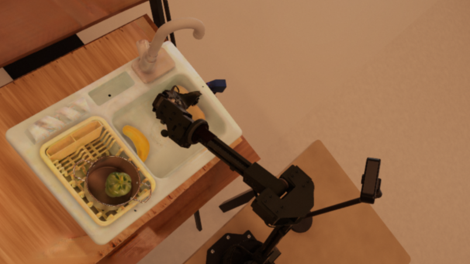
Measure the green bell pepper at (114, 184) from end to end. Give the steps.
Physical size ≈ 4.7 cm
Endpoints: (105, 184), (130, 184)
Size in pixels = 130 - 105 = 25 px
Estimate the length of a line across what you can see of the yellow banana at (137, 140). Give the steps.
Physical size ≈ 7.4 cm
Endpoints: (128, 125), (147, 155)
Size in pixels = √((147 - 128)² + (155 - 125)²) = 36 px
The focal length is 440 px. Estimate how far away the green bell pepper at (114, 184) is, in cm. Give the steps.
Depth = focal length × physical size / size in pixels = 440 × 4.7 / 25 = 82.7 cm
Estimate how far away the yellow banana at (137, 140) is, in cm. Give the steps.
Depth = focal length × physical size / size in pixels = 440 × 7.4 / 36 = 90.4 cm
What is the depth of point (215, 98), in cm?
97.2
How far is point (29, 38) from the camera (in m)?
0.822
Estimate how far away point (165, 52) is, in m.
0.934
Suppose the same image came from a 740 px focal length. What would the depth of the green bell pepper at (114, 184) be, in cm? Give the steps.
Depth = focal length × physical size / size in pixels = 740 × 4.7 / 25 = 139.1 cm
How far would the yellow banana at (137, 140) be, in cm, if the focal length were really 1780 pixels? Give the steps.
Depth = focal length × physical size / size in pixels = 1780 × 7.4 / 36 = 365.9 cm
